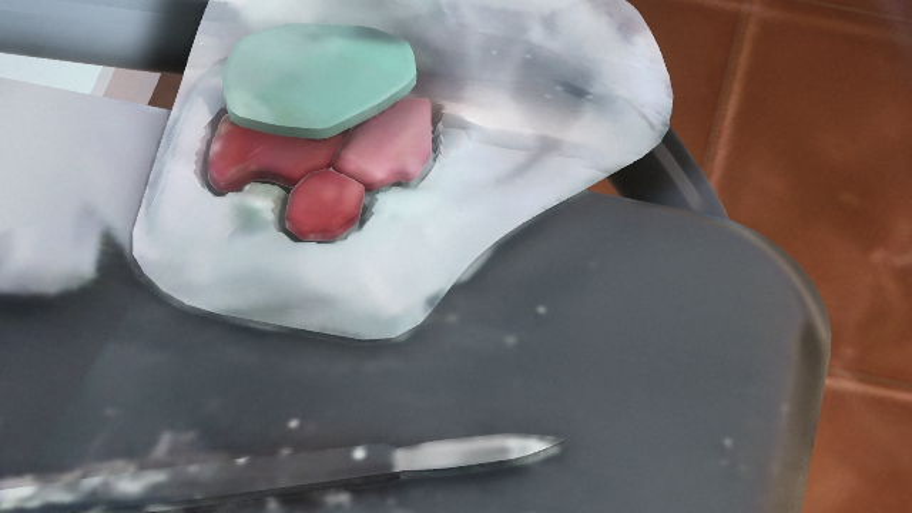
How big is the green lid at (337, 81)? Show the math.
True size ≈ 5.9 cm
Endpoints: (222, 77), (413, 85)
Apparent size = sqrt((413 - 222)^2 + (85 - 77)^2) = 191 px
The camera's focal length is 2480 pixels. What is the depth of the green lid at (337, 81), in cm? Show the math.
Depth = focal length * true size / apparent size = 2480 * 5.9 / 191 = 76.6 cm
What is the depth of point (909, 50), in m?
2.07
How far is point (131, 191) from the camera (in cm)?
76.7
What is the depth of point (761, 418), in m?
0.72
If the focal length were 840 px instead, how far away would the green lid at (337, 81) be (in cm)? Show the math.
Depth = focal length * true size / apparent size = 840 * 5.9 / 191 = 25.9 cm
